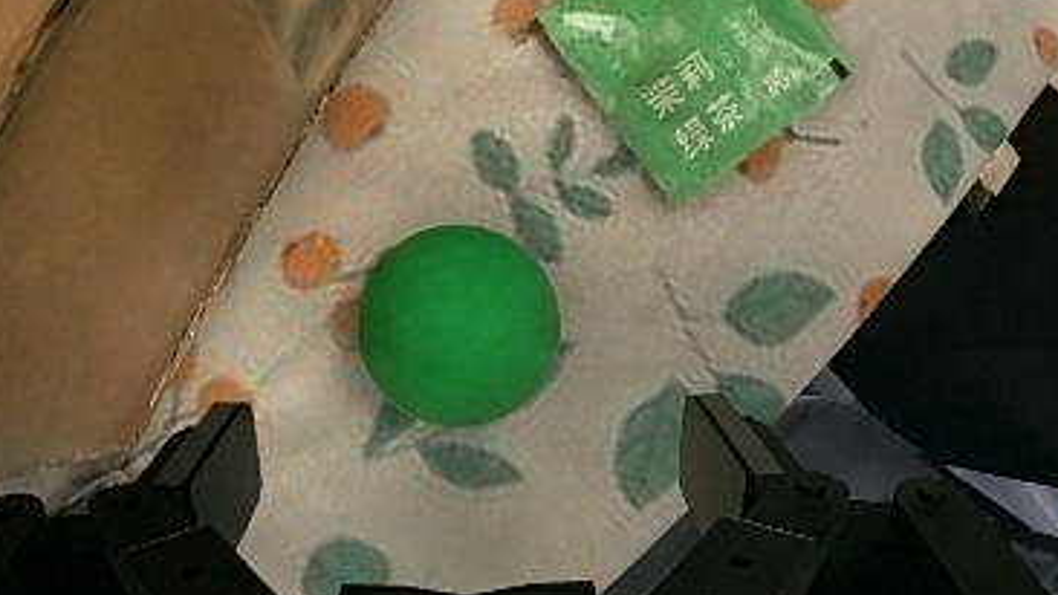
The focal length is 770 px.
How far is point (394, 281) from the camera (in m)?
0.216
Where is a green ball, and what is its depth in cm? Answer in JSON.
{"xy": [495, 339], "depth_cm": 20.9}
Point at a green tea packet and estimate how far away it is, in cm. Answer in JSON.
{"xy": [666, 47], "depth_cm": 27.1}
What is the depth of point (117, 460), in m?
0.260
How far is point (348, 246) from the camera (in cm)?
27.0
